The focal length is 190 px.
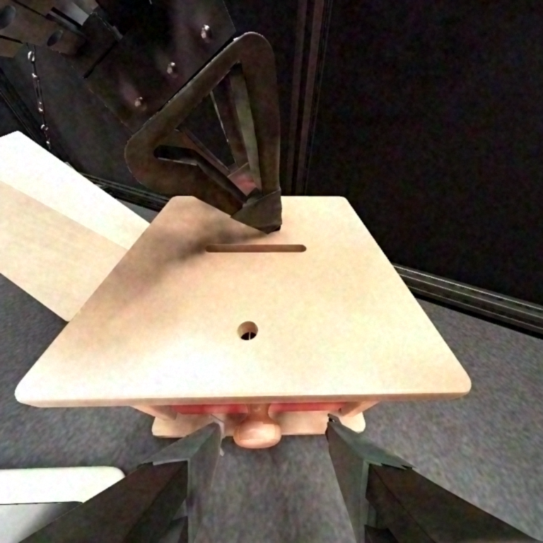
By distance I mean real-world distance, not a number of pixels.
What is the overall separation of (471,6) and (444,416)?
11.27 inches

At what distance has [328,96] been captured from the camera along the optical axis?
186 millimetres

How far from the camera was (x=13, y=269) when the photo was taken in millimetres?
151

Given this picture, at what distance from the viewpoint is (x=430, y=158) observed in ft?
0.59

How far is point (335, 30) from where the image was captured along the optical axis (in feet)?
0.52

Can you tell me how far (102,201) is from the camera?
19.4 cm

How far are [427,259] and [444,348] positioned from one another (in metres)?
0.21

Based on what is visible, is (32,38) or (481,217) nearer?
(32,38)

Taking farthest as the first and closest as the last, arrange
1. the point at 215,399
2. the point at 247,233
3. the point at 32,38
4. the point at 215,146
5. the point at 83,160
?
the point at 83,160, the point at 215,146, the point at 247,233, the point at 215,399, the point at 32,38

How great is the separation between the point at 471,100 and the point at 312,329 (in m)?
0.22

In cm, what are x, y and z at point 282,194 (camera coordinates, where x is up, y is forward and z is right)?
(11.0, 27.4, 1.6)

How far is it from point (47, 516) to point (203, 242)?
0.15 meters

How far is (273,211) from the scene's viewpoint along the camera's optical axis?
0.10m

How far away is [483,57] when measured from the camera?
13.5 cm

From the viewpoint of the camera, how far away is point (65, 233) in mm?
151

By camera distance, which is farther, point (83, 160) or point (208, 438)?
point (83, 160)

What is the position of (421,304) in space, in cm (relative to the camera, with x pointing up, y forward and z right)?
(-3.8, 22.0, 17.4)
